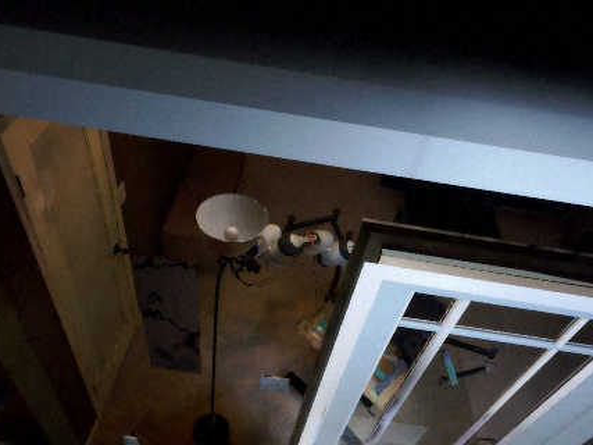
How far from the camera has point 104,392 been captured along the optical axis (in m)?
2.76

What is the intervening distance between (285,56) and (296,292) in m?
2.87

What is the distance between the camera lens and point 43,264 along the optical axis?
173.3 centimetres

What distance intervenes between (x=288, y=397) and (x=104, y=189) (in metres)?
1.78

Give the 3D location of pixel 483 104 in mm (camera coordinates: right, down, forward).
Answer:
(371, -232, 907)

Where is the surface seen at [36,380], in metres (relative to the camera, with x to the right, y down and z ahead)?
(-1.088, 0.660, 1.856)

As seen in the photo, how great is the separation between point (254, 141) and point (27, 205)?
44.87 inches

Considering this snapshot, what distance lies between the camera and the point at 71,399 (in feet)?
7.39

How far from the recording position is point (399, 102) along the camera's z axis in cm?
88.0

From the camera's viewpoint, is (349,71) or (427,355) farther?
(427,355)

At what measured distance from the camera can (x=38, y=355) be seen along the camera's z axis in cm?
183.3

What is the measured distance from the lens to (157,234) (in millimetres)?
3389

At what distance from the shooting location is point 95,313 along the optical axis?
2411 millimetres

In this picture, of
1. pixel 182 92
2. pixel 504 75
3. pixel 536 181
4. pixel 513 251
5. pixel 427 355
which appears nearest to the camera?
pixel 182 92

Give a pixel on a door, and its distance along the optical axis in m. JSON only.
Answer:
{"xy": [81, 207], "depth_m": 2.036}

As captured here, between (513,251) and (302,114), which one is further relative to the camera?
(513,251)

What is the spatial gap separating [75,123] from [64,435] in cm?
201.0

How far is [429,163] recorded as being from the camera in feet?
2.85

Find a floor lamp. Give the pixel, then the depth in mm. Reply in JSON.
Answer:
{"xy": [224, 224], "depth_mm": 1709}
